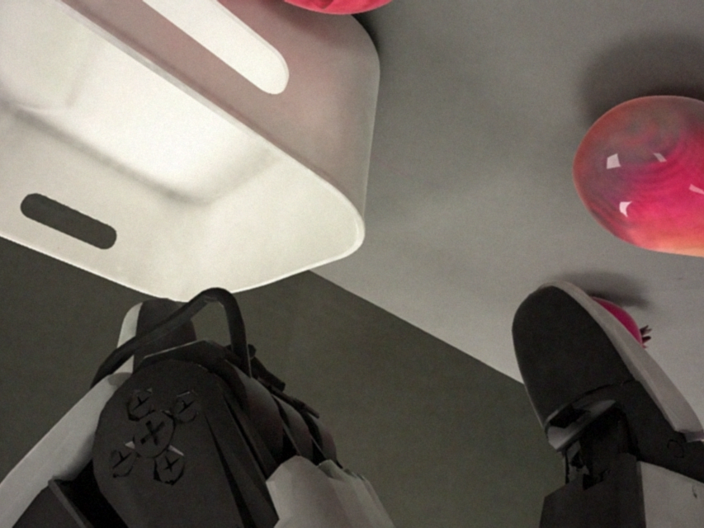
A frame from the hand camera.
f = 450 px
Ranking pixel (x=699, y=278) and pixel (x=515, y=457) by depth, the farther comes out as pixel (x=515, y=457).
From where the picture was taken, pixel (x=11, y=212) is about 0.327 meters away.
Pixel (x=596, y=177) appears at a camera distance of 0.198 meters.
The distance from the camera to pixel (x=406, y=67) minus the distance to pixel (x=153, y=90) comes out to -0.056 meters.
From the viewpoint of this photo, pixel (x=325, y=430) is 0.092 meters away.
